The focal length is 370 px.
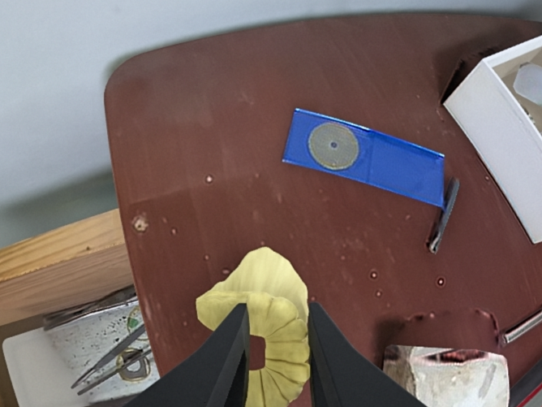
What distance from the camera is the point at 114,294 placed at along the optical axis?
0.310 m

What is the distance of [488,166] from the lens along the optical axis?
7.18 inches

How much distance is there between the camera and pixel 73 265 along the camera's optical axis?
19.7 centimetres

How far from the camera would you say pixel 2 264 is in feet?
0.592

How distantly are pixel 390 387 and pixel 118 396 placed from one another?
11.68 inches

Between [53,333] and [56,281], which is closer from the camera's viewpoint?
[56,281]

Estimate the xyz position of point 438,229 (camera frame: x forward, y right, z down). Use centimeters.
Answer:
(16.4, 8.1, 1.2)

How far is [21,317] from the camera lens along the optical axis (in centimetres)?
28.6

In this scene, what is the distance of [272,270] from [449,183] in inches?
4.30

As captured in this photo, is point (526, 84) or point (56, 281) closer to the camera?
point (526, 84)

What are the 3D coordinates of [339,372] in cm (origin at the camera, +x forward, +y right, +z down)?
(6.5, 1.3, 3.3)

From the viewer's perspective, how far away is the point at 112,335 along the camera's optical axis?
0.295 m

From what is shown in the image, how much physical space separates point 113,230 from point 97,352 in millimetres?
168

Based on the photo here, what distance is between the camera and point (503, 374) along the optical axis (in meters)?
0.114

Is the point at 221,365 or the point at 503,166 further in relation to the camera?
the point at 503,166

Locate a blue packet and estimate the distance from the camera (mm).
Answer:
(337,149), 175 mm

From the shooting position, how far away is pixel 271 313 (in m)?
0.106
